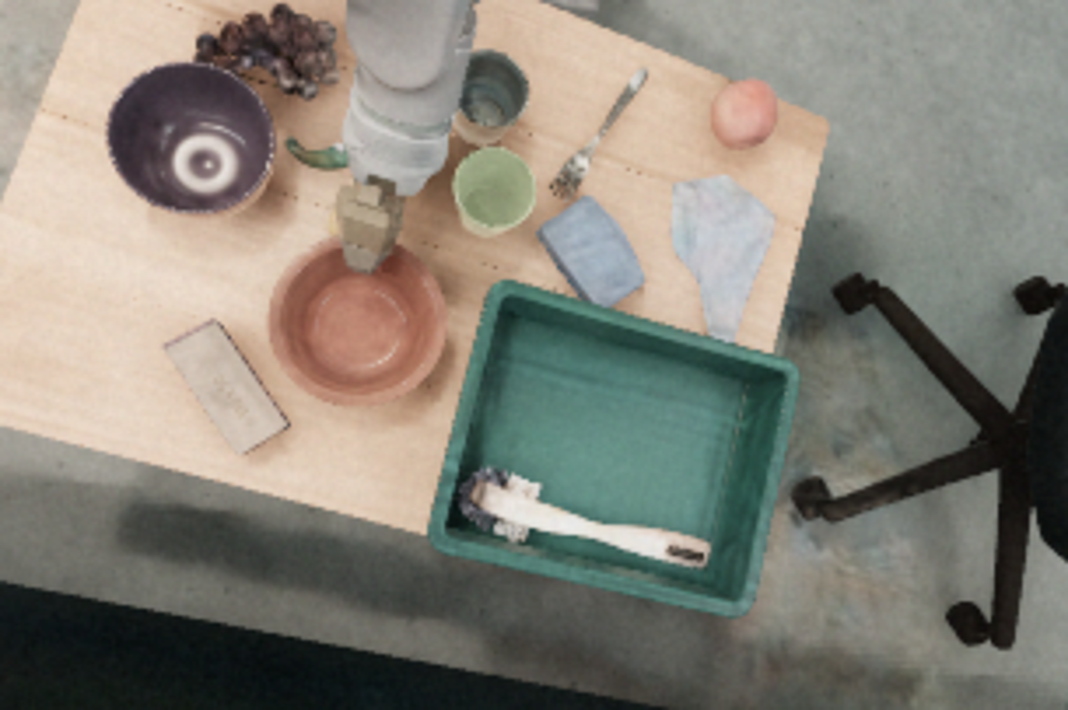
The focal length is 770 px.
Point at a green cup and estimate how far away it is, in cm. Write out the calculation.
Pixel: (484, 190)
Opposite edges: (495, 146), (495, 234)
Apparent size = 234 - 146 = 88 px
Real size ~ 9.5 cm
Depth = focal length * real size / apparent size = 770 * 9.5 / 88 = 83.1 cm
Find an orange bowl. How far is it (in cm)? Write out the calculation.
Pixel: (348, 323)
Opposite edges: (266, 321), (447, 321)
Apparent size = 447 - 266 = 181 px
Real size ~ 16.7 cm
Depth = focal length * real size / apparent size = 770 * 16.7 / 181 = 71.0 cm
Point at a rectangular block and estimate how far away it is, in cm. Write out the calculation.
Pixel: (194, 358)
Opposite edges: (189, 330), (266, 443)
Apparent size = sqrt((266 - 189)**2 + (443 - 330)**2) = 137 px
Real size ~ 12.7 cm
Depth = focal length * real size / apparent size = 770 * 12.7 / 137 = 71.4 cm
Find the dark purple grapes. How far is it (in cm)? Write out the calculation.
Pixel: (288, 40)
Opposite edges: (264, 69), (287, 3)
Apparent size = sqrt((287 - 264)**2 + (69 - 3)**2) = 70 px
Real size ~ 6.7 cm
Depth = focal length * real size / apparent size = 770 * 6.7 / 70 = 73.7 cm
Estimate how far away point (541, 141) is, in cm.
83.7
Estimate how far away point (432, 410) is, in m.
0.790
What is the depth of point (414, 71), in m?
0.521
